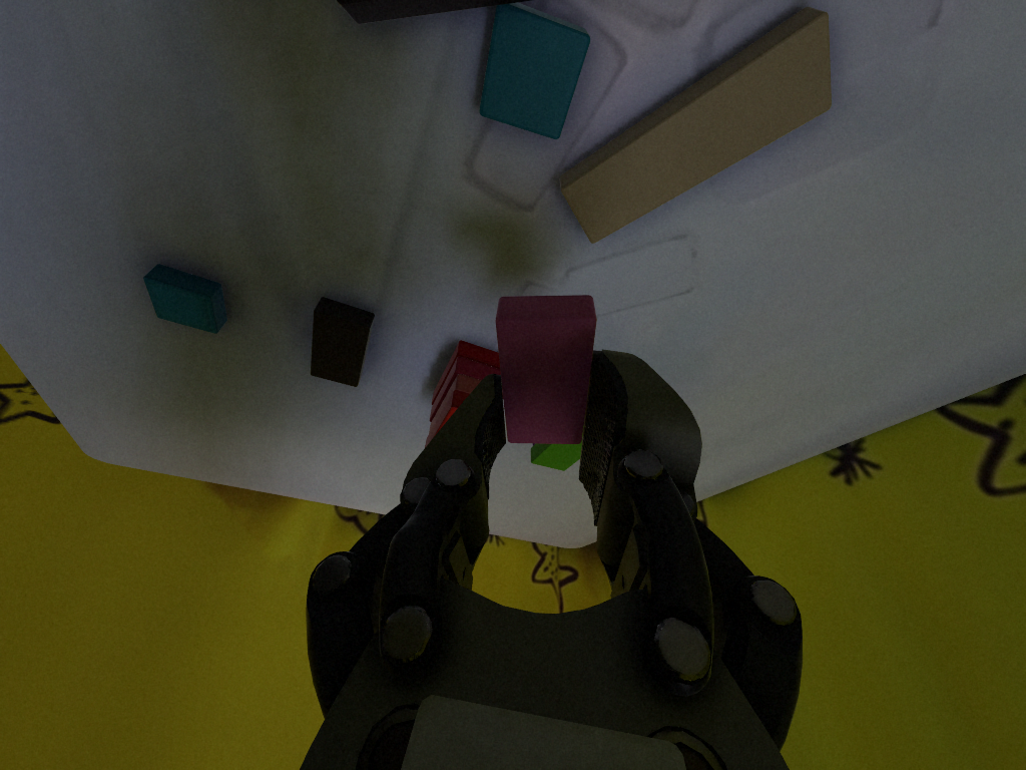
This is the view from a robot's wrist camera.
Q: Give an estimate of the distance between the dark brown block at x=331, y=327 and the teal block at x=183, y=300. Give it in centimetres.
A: Estimated: 7.4 centimetres.
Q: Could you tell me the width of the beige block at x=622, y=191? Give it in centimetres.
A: 3.2 centimetres wide.
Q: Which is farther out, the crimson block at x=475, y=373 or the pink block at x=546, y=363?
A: That would be the crimson block.
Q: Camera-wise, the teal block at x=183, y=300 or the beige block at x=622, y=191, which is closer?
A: The beige block, it seems.
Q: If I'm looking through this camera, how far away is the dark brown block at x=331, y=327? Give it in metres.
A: That's 0.208 metres.
